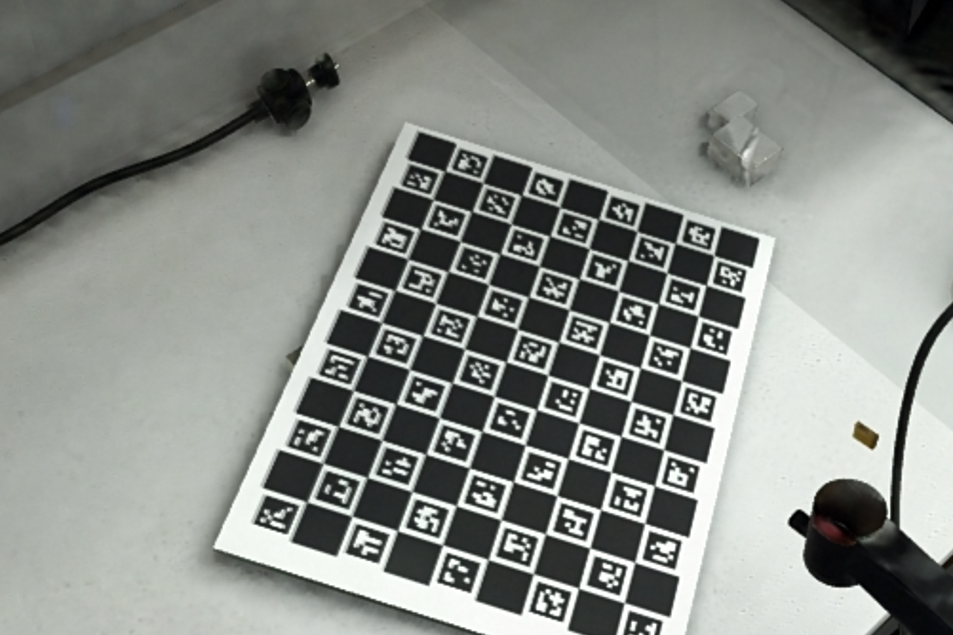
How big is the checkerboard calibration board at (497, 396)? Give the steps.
Physical span ≈ 29.2 cm
Endpoints: (309, 336), (722, 468)
Span in pixels = sqrt((722 - 309)^2 + (468 - 336)^2) = 434 px
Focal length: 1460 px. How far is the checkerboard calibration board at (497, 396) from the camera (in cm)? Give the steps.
Depth = focal length * physical span / span in pixels = 1460 * 29.2 / 434 = 98.2 cm
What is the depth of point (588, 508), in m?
0.95
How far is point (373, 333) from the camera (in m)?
0.99
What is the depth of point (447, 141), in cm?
109.8
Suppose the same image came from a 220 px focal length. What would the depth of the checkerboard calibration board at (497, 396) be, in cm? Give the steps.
Depth = focal length * physical span / span in pixels = 220 * 29.2 / 434 = 14.8 cm
